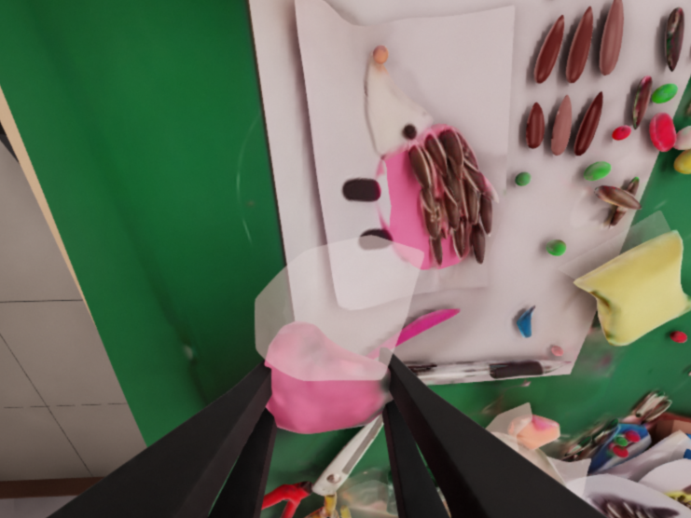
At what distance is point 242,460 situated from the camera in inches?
3.03

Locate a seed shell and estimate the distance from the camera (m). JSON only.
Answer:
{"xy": [554, 36], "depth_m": 0.115}

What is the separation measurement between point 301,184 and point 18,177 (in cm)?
126.1

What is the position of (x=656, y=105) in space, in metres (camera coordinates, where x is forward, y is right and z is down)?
(0.132, 0.160, -0.080)

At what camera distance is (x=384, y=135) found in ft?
0.418

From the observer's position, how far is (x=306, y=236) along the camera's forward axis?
148 mm

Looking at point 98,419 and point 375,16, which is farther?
point 98,419

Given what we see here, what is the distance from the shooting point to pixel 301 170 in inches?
5.29

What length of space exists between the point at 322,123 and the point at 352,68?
28 mm

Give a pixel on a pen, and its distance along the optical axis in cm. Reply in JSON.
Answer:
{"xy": [540, 368], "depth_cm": 18.4}

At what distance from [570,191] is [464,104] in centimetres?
8.3

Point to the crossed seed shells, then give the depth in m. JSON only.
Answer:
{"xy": [628, 199], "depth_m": 0.142}

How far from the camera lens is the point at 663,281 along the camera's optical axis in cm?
14.4

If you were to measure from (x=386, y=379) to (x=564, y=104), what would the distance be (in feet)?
0.513

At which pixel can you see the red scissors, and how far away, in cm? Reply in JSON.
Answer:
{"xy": [343, 470], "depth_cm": 21.2}

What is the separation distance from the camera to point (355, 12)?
0.365 ft

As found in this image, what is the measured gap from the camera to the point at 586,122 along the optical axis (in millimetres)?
129

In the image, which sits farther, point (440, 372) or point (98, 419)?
point (98, 419)

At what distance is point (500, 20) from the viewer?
0.371 feet

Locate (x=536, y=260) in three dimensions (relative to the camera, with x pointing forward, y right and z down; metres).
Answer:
(0.162, 0.123, 0.001)

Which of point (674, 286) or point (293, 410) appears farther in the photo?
point (674, 286)
